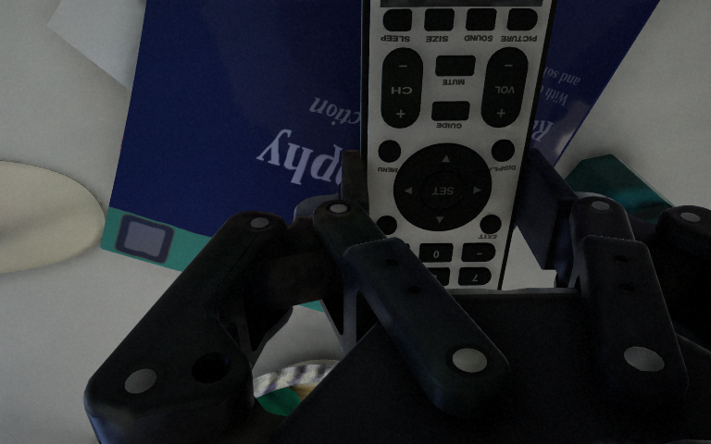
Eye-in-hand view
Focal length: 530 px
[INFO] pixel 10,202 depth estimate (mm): 279
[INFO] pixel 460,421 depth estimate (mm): 75
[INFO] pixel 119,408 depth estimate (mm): 74
